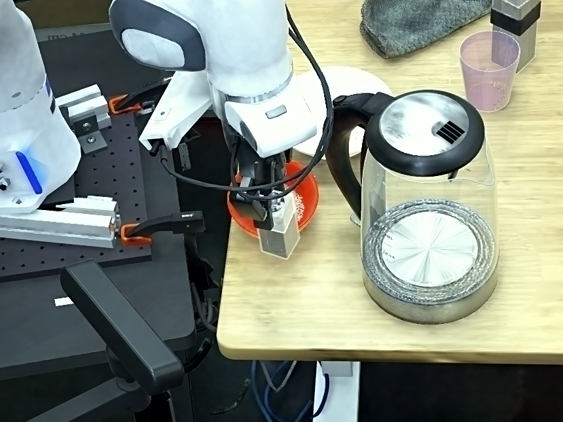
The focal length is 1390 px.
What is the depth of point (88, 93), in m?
1.90
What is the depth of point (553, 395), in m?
2.42
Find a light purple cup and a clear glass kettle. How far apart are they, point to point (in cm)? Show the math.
Light purple cup: at (497, 51), depth: about 177.1 cm
Clear glass kettle: at (417, 255), depth: about 149.2 cm
Difference across the image: about 29.5 cm
Depth difference = 177.1 - 149.2 = 27.9 cm
Total distance = sqrt(difference across the image^2 + depth difference^2) = sqrt(29.5^2 + 27.9^2) = 40.6 cm
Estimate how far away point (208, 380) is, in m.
2.52
